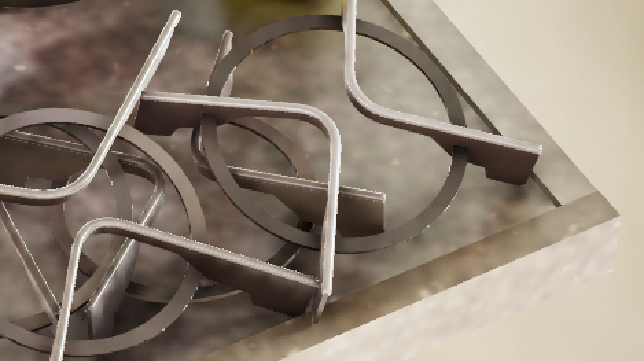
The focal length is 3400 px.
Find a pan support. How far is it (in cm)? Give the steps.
Location: (462, 139)
Edge pixels: (252, 32), (418, 234)
Span in the image = sqrt((418 - 252)**2 + (234 - 32)**2) = 261 px
True span ~ 14.2 cm
Depth = focal length * true span / span in the image = 3400 * 14.2 / 261 = 185.0 cm
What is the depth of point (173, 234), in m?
1.789
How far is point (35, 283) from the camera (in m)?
1.711
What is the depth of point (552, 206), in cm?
180.5
